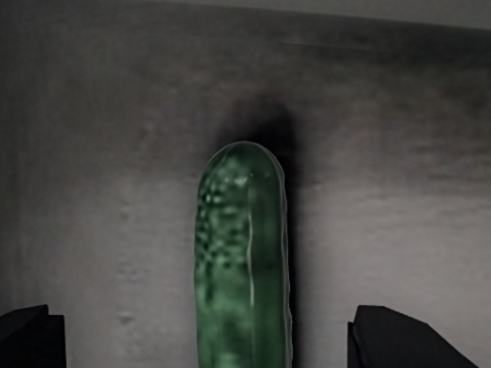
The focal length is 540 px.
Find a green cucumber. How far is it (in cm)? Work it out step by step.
Position in the image: (241, 226)
Edge pixels: (193, 285), (288, 281)
Apparent size = √((288 − 193)² + (285 − 281)²) = 95 px
Actual size ≈ 1.9 cm
Distance = focal length × actual size ÷ apparent size = 540 × 1.9 ÷ 95 = 10.8 cm
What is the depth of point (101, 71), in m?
0.117
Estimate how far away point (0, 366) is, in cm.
6.4
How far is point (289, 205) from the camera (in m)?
0.119
